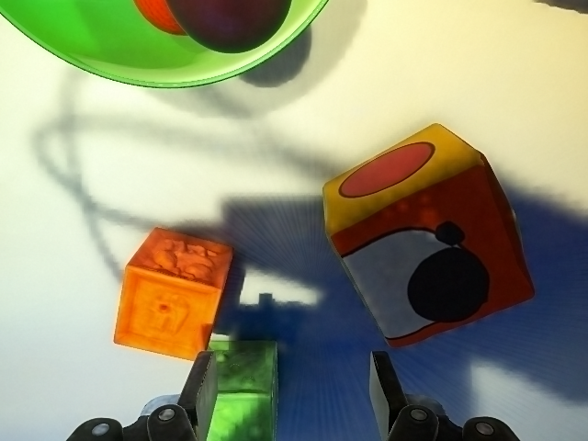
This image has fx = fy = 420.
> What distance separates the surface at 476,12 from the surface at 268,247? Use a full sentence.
The distance from the surface at 476,12 to the surface at 268,247 is 183 millimetres.
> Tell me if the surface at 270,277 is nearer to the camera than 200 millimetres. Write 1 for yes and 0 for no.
0
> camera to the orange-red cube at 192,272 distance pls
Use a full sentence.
Relative to the camera, the orange-red cube at 192,272 sits at a depth of 242 millimetres.
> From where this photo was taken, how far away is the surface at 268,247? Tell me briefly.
The surface at 268,247 is at a depth of 283 millimetres.
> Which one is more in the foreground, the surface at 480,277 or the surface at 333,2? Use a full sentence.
Of the surface at 333,2 and the surface at 480,277, the one nearer the lens is the surface at 480,277.
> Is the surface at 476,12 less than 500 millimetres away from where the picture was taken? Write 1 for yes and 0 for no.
1
